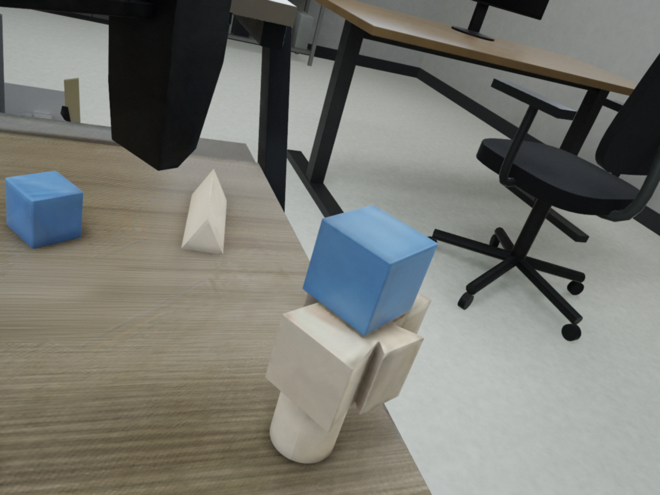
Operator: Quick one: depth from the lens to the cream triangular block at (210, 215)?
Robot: 35 centimeters.
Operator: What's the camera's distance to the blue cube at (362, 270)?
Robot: 18 centimeters.
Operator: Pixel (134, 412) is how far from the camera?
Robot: 23 centimeters.
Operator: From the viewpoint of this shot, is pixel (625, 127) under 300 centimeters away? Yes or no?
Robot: Yes.
